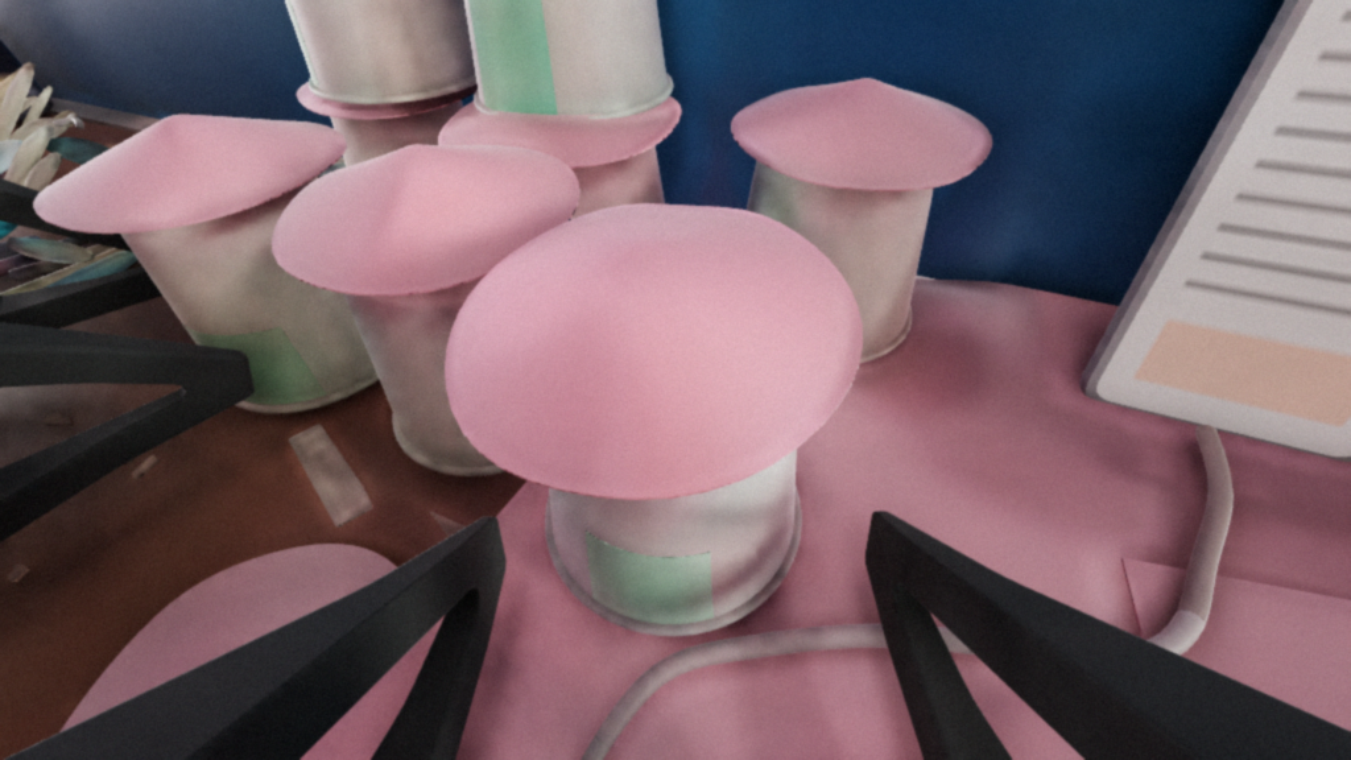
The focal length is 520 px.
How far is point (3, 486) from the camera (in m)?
0.123
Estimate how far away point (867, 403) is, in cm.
17.1
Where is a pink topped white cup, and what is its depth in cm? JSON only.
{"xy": [645, 334], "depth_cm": 8.0}
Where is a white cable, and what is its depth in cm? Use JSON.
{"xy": [874, 635], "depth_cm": 11.6}
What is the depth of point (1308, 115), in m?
0.127
